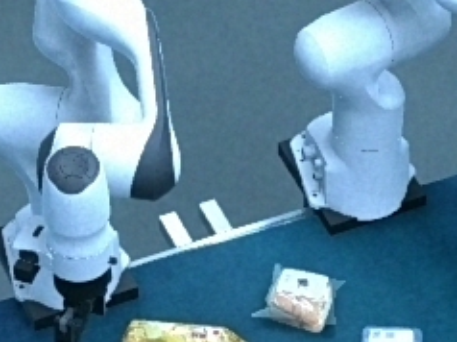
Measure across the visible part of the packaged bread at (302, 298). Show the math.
Actual span ≈ 11.0 cm
Edge pixels: (268, 290), (334, 307)
Apparent span = √((334 − 268)² + (307 − 290)²) = 68 px
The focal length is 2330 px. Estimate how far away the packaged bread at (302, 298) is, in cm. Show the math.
Depth = focal length × actual span / apparent span = 2330 × 11.0 / 68 = 376.9 cm
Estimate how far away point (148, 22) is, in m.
3.10
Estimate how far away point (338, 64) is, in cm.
344.0
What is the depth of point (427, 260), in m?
3.68
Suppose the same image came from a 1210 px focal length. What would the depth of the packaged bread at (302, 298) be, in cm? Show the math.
Depth = focal length × actual span / apparent span = 1210 × 11.0 / 68 = 195.7 cm
